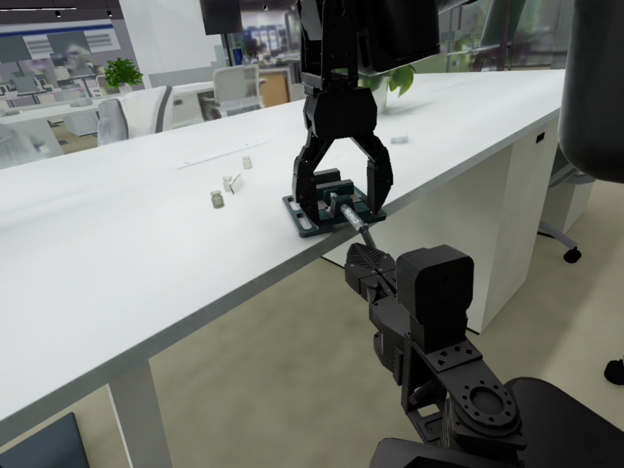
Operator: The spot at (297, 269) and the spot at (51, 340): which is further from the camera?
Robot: the spot at (297, 269)
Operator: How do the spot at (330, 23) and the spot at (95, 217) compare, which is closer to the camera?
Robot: the spot at (330, 23)
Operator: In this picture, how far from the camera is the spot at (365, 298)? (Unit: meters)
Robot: 0.395 metres
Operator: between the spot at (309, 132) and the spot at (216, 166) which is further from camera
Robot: the spot at (216, 166)
